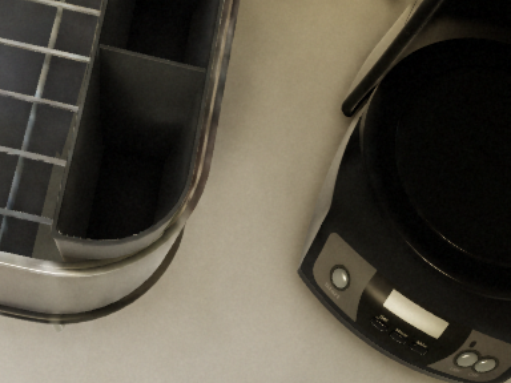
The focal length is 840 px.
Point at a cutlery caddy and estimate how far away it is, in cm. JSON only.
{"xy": [144, 104], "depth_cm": 39.6}
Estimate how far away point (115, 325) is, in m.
0.48
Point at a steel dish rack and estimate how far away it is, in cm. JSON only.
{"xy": [47, 302], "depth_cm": 39.1}
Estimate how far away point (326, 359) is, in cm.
49.7
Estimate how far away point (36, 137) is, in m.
0.48
